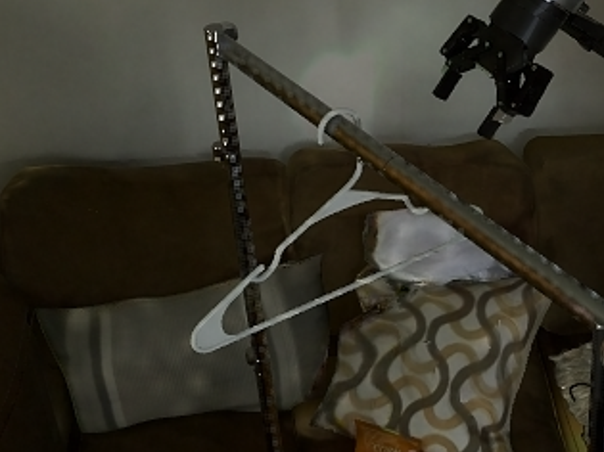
### If you measured straight from the white coat hanger at (x=209, y=338) to the wavy patterned pillow at (x=392, y=359) with a ruler, what would you get (feet)? Leave out the unit.
3.9

### If you measured straight from the point at (x=211, y=387) to the point at (x=376, y=370) with a ruler, what would you get (feet)? Leave out the unit.
1.3

### If you measured straight from the point at (x=238, y=119) to the point at (x=106, y=380) with a ruler, what would you get (feet)? Leave out the unit.
2.3

